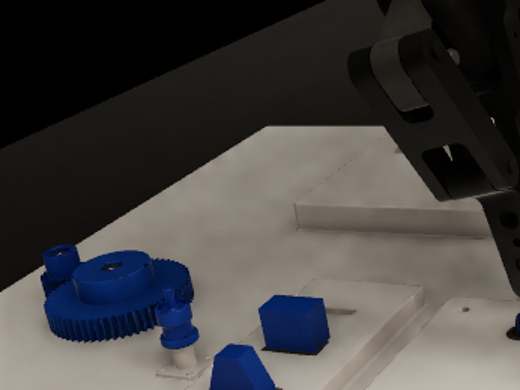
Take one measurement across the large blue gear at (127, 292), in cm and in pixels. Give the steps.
Physical size ≈ 6.2 cm
Endpoints: (45, 313), (190, 277)
Size in pixels = √((190 − 45)² + (313 − 277)²) = 149 px
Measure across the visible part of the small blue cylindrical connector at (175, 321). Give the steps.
Physical size ≈ 2.3 cm
Endpoints: (166, 286), (182, 347)
Size in pixels = √((182 − 166)² + (347 − 286)²) = 63 px
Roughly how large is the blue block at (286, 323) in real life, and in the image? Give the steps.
Physical size ≈ 2.4 cm
Endpoints: (261, 323), (327, 323)
Size in pixels = 327 − 261 = 66 px
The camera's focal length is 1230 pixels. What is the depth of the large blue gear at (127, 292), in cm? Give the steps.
Depth = focal length × physical size / size in pixels = 1230 × 6.2 / 149 = 51.2 cm
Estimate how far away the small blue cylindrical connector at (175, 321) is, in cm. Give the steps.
Depth = focal length × physical size / size in pixels = 1230 × 2.3 / 63 = 44.9 cm
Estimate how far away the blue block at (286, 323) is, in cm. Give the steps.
Depth = focal length × physical size / size in pixels = 1230 × 2.4 / 66 = 44.7 cm
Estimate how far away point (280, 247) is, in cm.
56.6
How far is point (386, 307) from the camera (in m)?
0.47
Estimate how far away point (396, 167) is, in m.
0.60
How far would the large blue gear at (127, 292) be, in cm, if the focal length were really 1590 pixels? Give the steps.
Depth = focal length × physical size / size in pixels = 1590 × 6.2 / 149 = 66.2 cm
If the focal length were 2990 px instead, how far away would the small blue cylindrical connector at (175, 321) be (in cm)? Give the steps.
Depth = focal length × physical size / size in pixels = 2990 × 2.3 / 63 = 109.2 cm
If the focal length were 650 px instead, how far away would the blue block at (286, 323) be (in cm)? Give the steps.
Depth = focal length × physical size / size in pixels = 650 × 2.4 / 66 = 23.6 cm
